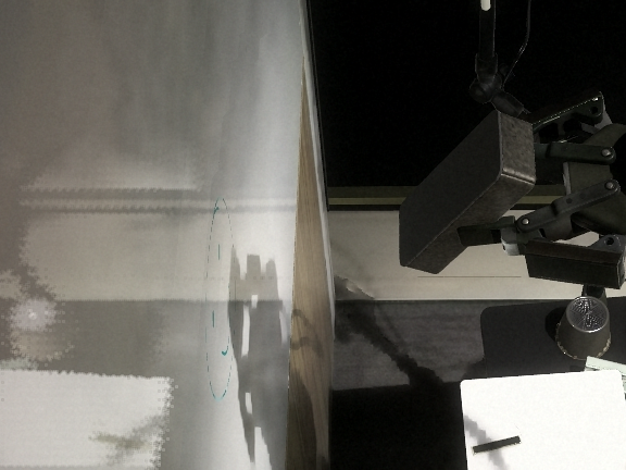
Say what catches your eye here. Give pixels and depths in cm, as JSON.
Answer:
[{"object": "grey rectangular block", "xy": [491, 168], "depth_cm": 79.6}, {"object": "steel cup", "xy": [581, 319], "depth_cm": 166.7}]

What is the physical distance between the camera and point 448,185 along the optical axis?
2.775 feet

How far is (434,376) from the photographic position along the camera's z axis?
252.3 centimetres

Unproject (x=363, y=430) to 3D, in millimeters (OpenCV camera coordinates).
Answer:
(96, 372, 2474)

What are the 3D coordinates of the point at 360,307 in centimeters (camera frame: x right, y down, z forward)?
(9.5, 14.5, 261.4)

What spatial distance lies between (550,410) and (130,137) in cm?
105.7

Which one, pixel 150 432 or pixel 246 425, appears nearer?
pixel 150 432

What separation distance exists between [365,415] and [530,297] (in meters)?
0.41

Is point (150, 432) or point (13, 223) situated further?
point (150, 432)

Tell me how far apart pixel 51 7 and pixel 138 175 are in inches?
6.95

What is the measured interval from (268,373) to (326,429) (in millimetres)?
1022

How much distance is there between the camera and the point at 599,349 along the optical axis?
66.59 inches

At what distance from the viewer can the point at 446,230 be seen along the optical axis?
83.9cm

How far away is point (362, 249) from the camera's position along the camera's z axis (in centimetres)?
268.2

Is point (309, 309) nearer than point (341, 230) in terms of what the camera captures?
Yes

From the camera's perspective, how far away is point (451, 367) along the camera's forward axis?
2532 mm

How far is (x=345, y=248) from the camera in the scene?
8.811ft

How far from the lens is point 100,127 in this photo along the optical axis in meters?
0.59
